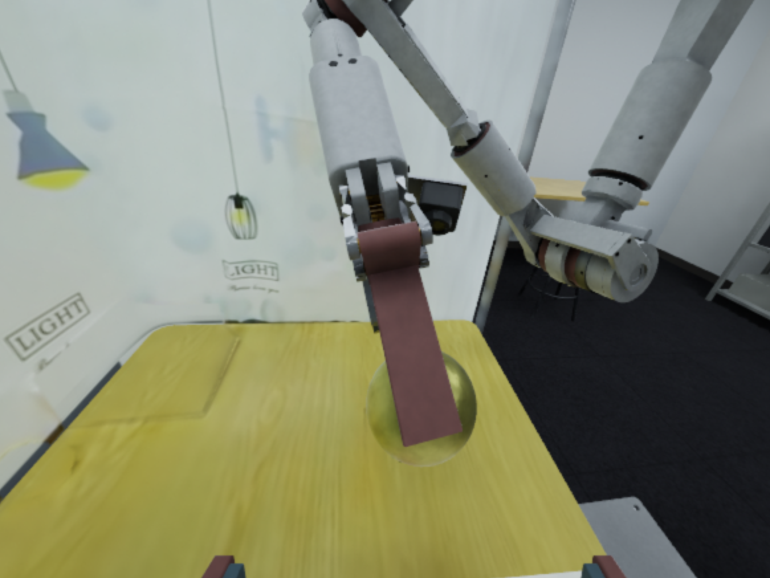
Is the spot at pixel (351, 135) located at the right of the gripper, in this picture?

Nope

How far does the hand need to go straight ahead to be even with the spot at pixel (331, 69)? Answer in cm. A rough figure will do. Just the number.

12

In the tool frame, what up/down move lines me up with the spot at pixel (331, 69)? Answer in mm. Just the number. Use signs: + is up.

168

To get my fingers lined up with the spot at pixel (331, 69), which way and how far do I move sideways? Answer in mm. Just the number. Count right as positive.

-43

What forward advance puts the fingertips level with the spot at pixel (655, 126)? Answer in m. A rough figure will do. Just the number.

0.27

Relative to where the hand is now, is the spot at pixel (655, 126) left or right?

right

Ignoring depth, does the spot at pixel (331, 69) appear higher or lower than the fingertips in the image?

Higher

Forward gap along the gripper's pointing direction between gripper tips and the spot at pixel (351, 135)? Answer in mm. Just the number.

91

